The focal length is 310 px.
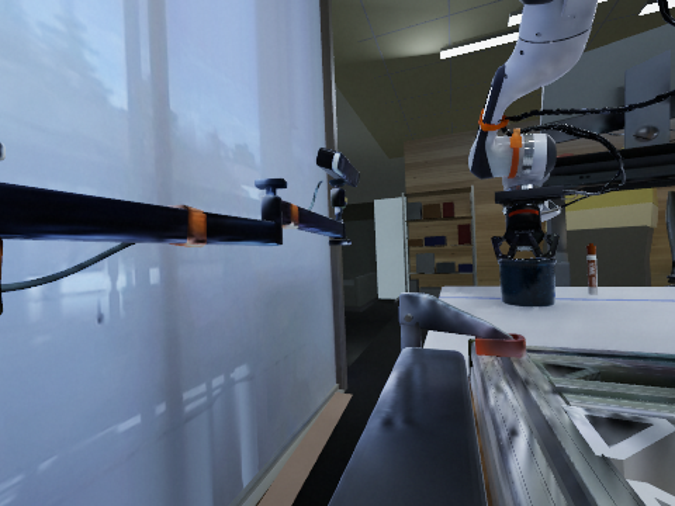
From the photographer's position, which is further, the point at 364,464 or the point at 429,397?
the point at 429,397

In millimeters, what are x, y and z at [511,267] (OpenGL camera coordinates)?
(355, -31, -620)

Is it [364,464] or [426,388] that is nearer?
[364,464]

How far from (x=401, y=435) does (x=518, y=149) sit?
0.77 m

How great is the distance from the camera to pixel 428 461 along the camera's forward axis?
100 mm

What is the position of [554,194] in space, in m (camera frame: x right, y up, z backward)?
(0.474, 0.125, -0.662)

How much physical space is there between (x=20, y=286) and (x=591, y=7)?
77.3cm

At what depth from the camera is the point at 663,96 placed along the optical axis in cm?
47.8

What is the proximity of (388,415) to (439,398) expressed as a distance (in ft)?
0.10

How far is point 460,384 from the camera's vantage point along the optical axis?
0.520ft

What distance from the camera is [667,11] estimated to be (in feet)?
1.44

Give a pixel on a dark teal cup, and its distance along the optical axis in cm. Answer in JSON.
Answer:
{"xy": [536, 274], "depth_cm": 59.4}

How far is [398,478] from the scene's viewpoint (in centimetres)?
9.3

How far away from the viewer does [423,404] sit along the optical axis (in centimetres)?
13.9

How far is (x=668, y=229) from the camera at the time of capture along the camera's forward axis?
1468mm

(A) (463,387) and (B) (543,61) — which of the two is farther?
(B) (543,61)

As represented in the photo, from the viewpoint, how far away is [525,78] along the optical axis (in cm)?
57.9

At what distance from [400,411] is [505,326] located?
403 mm
